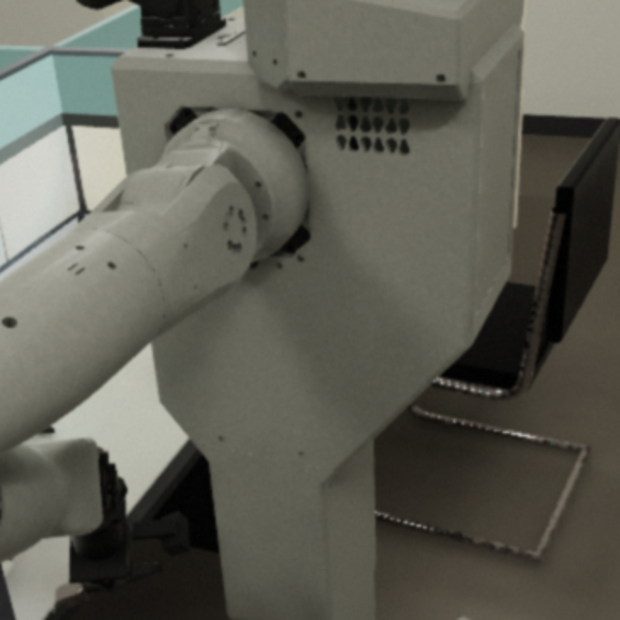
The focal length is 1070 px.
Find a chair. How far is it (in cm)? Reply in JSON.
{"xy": [573, 259], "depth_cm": 212.8}
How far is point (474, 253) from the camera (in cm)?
103.0
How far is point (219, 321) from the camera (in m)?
1.202
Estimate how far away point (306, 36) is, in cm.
93.9
